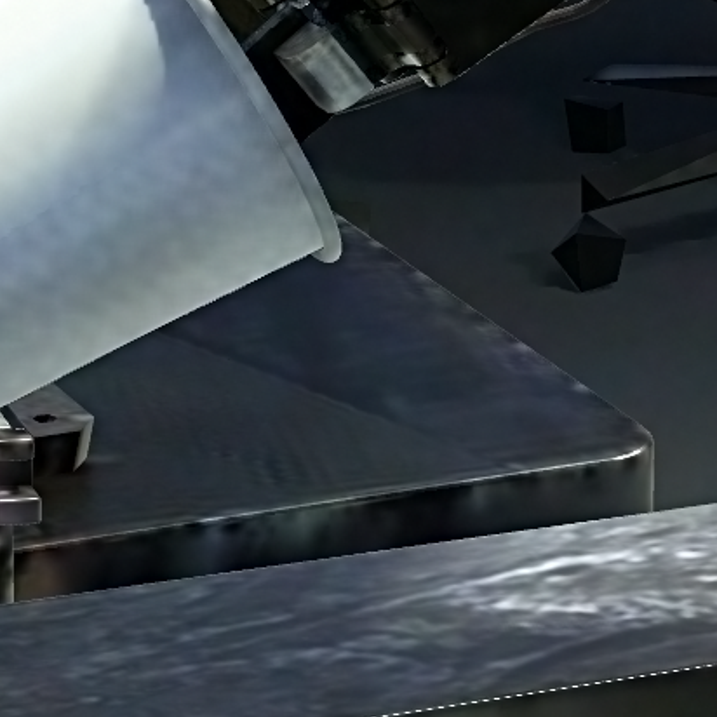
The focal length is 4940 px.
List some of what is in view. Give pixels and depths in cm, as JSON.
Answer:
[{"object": "white cup", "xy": [60, 155], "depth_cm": 95.7}]

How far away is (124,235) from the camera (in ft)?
3.156

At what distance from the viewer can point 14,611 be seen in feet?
3.639

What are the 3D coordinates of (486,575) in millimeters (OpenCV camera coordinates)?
(29, 50, 1135)

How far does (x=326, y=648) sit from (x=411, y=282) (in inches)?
16.75

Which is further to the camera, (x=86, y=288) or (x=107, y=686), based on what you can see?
(x=107, y=686)

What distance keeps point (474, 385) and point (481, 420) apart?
0.029 m

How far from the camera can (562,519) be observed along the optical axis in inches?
53.84

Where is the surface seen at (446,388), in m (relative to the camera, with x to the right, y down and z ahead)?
(0.025, 0.009, 1.419)

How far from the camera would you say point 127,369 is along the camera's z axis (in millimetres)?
1430

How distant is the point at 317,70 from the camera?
95.7cm

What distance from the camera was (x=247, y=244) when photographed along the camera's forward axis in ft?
3.199

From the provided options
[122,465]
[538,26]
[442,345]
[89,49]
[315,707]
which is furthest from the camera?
[538,26]

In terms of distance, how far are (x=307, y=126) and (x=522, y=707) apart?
0.164 m

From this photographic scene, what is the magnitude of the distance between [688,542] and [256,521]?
0.197m

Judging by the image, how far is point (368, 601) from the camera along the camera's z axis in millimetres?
1119

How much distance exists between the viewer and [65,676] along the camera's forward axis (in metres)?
1.075

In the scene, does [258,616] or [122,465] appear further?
[122,465]
